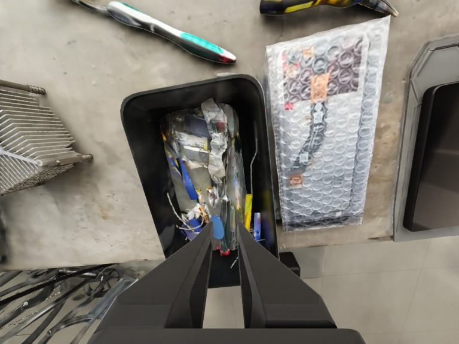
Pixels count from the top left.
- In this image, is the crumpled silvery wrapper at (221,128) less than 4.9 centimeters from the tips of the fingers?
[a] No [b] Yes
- a
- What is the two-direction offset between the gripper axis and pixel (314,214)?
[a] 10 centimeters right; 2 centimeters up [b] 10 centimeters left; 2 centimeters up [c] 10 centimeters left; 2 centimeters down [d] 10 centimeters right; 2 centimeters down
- d
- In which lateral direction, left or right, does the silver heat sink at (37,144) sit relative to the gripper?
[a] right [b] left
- b
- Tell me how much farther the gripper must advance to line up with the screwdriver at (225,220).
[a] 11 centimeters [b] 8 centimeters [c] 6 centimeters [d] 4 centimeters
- d
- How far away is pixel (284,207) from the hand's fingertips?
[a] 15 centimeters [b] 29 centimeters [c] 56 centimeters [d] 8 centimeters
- d
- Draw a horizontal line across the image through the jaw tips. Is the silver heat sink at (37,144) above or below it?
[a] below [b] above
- b
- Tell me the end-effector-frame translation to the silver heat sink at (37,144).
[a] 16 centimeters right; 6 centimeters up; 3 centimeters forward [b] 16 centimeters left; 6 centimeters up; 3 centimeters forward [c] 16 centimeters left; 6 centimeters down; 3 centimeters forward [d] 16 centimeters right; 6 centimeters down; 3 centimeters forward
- b
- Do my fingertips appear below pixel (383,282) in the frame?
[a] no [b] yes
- a
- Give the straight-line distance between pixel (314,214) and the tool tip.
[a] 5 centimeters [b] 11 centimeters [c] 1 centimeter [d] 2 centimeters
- b
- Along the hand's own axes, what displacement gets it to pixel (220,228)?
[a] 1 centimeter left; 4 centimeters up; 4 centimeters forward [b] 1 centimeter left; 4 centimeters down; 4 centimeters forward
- b
